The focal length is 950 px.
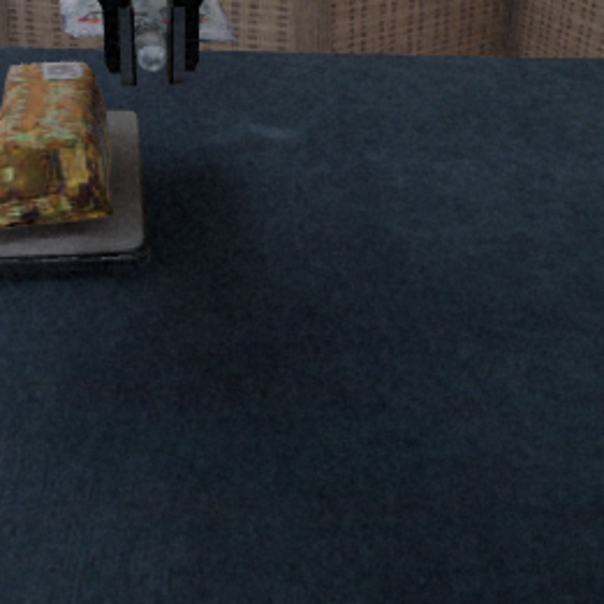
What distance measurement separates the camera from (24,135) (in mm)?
481

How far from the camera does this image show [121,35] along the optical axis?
410mm

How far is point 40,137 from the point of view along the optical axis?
479 mm

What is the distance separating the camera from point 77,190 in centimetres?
47.7

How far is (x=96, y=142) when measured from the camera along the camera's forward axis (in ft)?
1.586

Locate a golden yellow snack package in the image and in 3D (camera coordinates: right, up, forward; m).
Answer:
(42, 183), at (-0.131, 0.061, 0.472)
